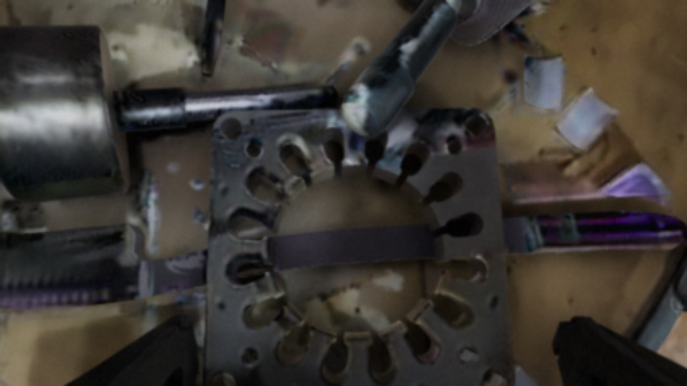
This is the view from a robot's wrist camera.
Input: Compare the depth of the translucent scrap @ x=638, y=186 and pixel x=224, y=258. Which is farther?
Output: translucent scrap @ x=638, y=186
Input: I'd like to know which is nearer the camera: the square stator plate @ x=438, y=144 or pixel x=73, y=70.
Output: pixel x=73, y=70
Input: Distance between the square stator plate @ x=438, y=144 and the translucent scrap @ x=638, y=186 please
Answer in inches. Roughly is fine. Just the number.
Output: 3
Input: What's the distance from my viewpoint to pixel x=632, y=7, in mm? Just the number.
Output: 153
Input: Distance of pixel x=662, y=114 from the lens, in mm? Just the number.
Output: 147
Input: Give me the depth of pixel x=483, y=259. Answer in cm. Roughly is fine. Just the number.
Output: 12
